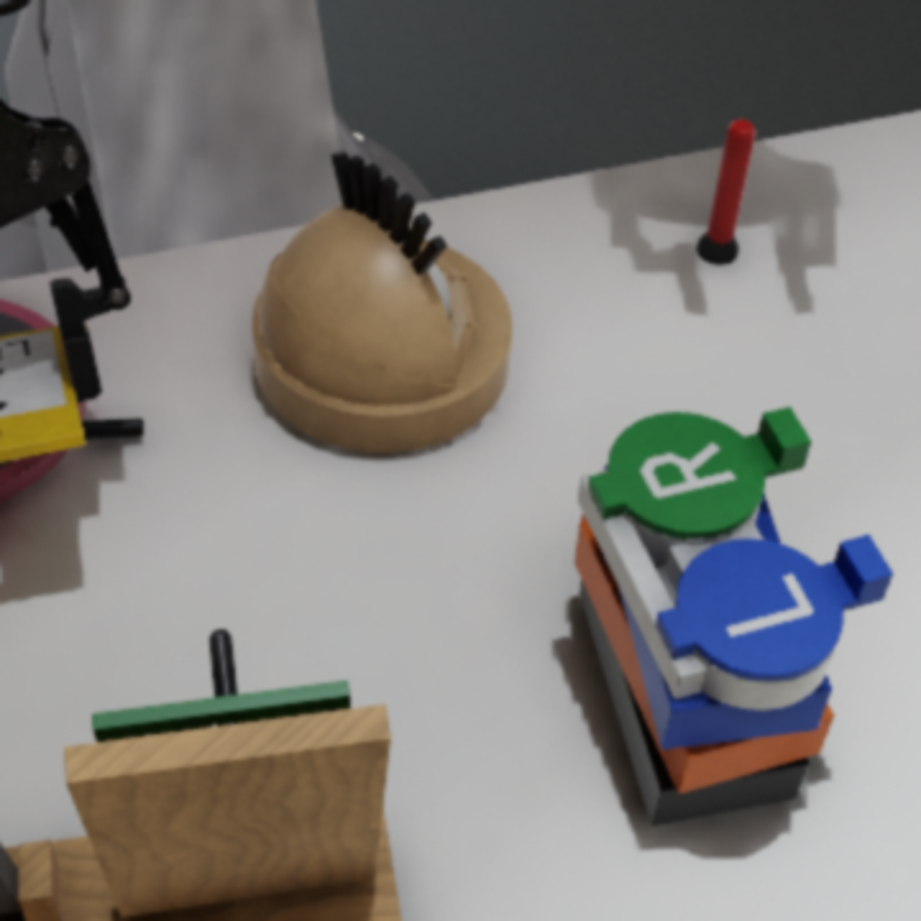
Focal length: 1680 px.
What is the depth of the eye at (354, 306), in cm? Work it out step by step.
Physical size ≈ 8.8 cm
Edge pixels: (272, 261), (503, 390)
Size in pixels = √((503 - 272)² + (390 - 261)²) = 265 px
Distance from the camera = focal length × physical size / size in pixels = 1680 × 8.8 / 265 = 55.8 cm
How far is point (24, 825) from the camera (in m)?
0.461
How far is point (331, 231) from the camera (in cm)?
54.3
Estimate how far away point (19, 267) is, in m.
1.359
